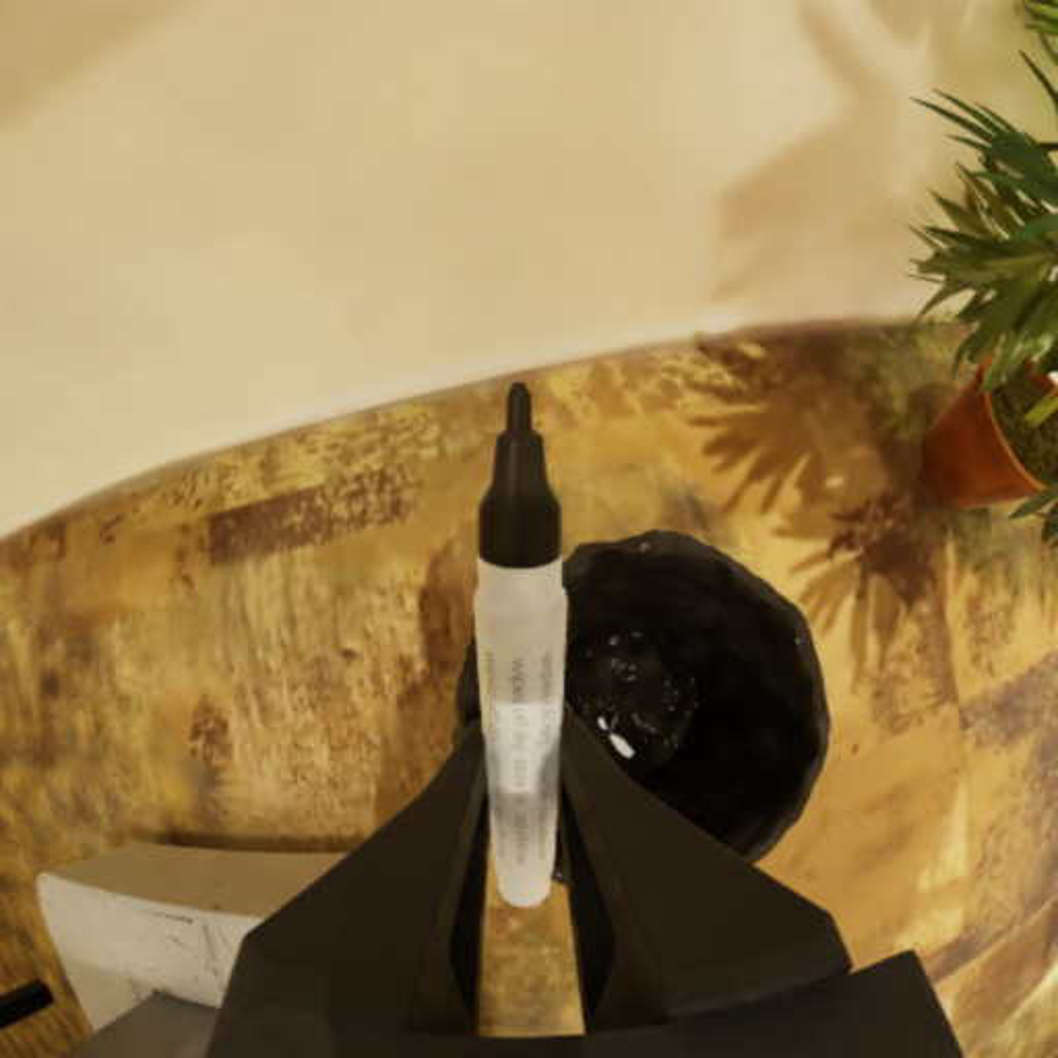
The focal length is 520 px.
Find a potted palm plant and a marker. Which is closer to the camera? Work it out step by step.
Potted palm plant: at (1009, 416), depth: about 44.3 cm
Marker: at (515, 633), depth: about 8.1 cm
Depths: 8.1 < 44.3
Closer: marker
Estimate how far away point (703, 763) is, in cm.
44.7
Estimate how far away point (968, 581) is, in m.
0.571
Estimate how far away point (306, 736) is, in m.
0.586
